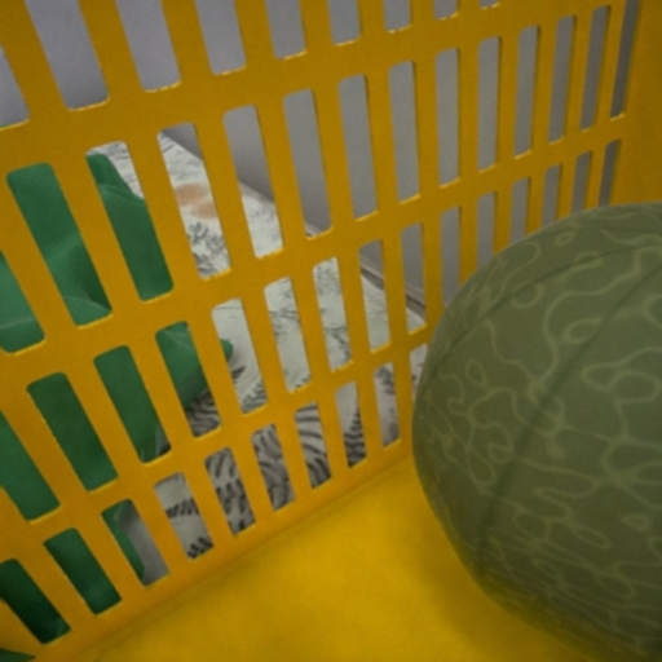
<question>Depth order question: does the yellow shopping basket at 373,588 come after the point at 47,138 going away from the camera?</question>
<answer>yep</answer>
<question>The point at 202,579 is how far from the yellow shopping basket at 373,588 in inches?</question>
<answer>2.2</answer>
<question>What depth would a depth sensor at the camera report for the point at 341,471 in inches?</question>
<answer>8.5</answer>
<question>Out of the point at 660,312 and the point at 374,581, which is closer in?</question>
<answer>point at 660,312</answer>
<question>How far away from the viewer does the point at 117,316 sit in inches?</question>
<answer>5.8</answer>
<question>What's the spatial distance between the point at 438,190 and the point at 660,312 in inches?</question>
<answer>3.3</answer>
